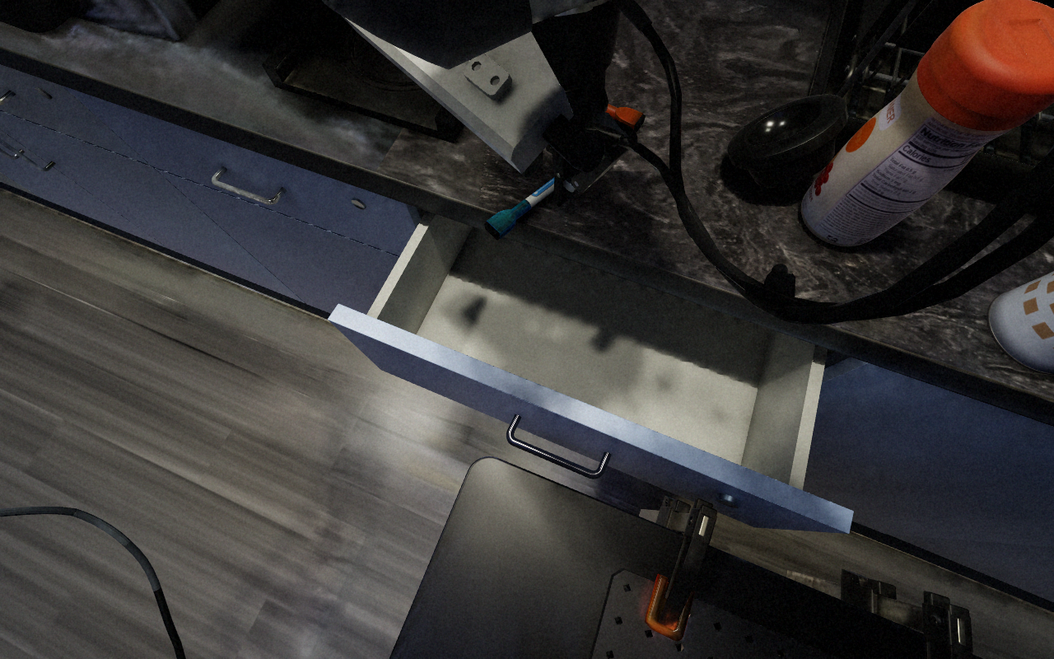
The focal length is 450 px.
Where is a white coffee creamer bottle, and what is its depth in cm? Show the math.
Pixel: (901, 152)
Endpoints: (858, 129), (931, 197)
Apparent span = sqrt((931 - 858)^2 + (197 - 129)^2) = 100 px
Actual span: about 7.2 cm
Depth = focal length * actual span / apparent span = 450 * 7.2 / 100 = 32.4 cm
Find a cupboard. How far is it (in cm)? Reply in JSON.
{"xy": [361, 273], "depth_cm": 79.0}
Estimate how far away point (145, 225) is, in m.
1.118
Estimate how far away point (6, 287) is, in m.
1.389
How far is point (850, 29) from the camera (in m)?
0.481
